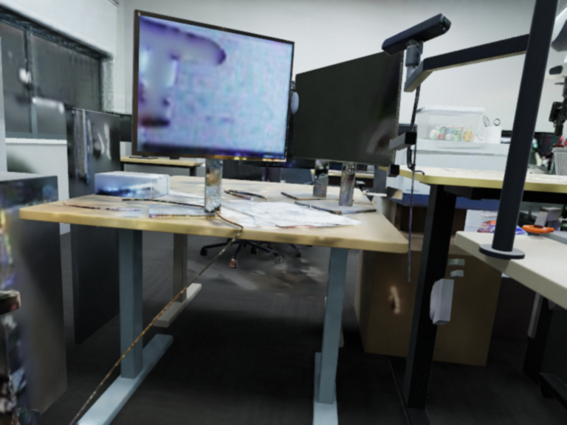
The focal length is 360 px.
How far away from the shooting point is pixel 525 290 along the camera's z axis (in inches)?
75.04

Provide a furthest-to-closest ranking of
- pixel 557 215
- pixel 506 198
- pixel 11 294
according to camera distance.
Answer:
pixel 11 294 → pixel 557 215 → pixel 506 198

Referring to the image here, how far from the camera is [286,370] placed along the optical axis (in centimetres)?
156.5

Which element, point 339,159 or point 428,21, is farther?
point 339,159

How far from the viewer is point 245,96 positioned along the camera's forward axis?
1.029 m

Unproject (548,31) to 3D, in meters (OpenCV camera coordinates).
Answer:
(0.346, -0.237, 0.476)

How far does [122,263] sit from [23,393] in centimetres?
48.2

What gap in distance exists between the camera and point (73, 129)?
1495 millimetres

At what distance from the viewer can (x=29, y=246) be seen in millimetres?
1117

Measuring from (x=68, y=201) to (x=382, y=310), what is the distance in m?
1.353

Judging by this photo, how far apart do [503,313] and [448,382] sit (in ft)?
2.097

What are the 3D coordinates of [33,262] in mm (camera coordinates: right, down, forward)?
(-782, 156, 1140)

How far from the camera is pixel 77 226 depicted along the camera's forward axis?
5.156 ft

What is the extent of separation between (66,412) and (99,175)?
0.828m

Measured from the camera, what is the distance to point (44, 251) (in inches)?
46.59

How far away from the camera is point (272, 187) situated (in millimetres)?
1966

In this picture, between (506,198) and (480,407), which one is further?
(480,407)
